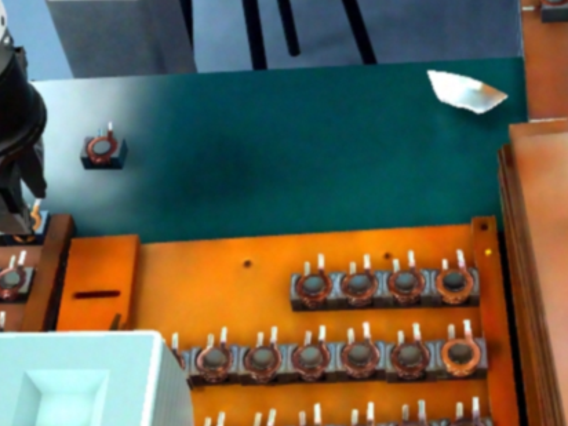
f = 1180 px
* **depth reading for the surface at 324,388:** 789 mm
* **3D distance between the copper coil core at 309,366 and the surface at 170,195:** 216 mm
* **estimated depth of the copper coil core at 309,366:** 783 mm
* **range to the surface at 22,407:** 495 mm
